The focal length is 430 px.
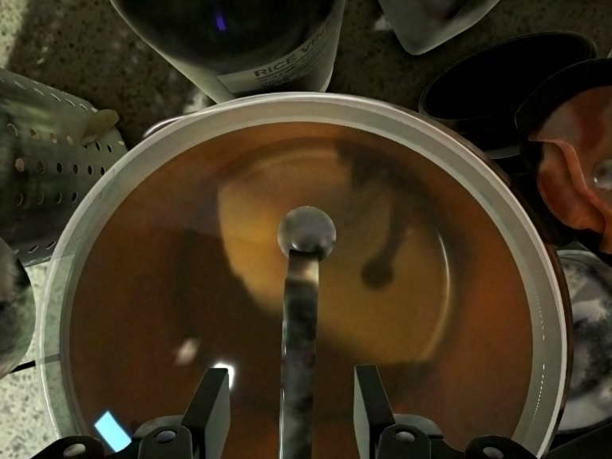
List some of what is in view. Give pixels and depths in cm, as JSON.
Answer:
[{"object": "wooden utensil", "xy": [99, 117], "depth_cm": 27.6}]

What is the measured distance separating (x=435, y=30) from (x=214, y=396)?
233 mm

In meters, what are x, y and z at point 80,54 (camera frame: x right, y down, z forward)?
(-0.161, -0.125, 0.308)

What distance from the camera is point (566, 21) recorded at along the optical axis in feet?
0.985

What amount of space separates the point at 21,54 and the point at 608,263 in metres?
0.378

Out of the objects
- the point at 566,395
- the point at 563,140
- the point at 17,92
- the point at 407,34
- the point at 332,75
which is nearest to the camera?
the point at 563,140

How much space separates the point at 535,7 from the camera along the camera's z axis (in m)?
0.300

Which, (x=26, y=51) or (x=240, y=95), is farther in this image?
(x=26, y=51)

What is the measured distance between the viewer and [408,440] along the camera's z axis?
3.96 inches

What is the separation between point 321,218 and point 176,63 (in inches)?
3.17

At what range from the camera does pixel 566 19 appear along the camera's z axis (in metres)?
0.300

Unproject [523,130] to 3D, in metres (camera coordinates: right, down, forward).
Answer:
(0.082, -0.037, 0.161)

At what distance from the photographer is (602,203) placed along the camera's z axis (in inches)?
6.28

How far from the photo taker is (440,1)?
219 mm

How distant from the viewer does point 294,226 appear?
156 mm

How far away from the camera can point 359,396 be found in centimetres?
13.3

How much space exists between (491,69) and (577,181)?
0.160 m

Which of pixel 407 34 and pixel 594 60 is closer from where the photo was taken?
pixel 594 60
